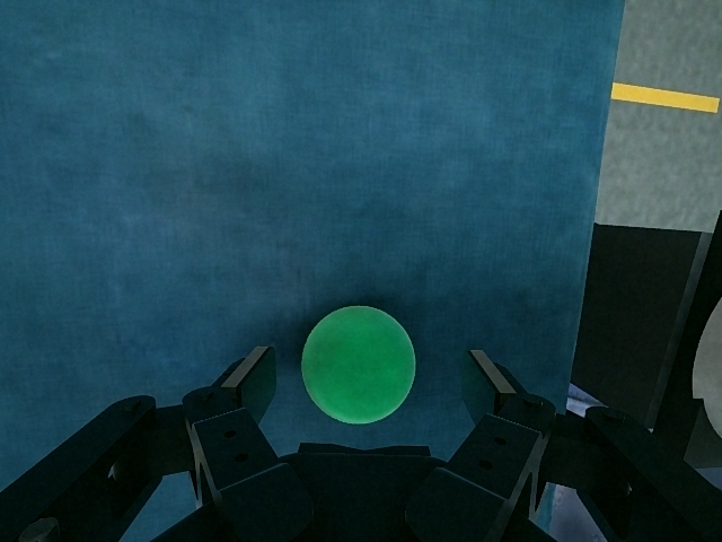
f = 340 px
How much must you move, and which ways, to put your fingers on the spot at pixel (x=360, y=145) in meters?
left: 0.004; up: 0.097; forward: 0.030
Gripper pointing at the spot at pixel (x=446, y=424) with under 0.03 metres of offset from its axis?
No
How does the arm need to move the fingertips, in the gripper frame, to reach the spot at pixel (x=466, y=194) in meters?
right: 0.050; up: 0.075; forward: 0.045
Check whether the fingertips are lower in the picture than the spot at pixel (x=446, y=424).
No
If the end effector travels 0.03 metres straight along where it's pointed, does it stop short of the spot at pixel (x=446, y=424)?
Yes
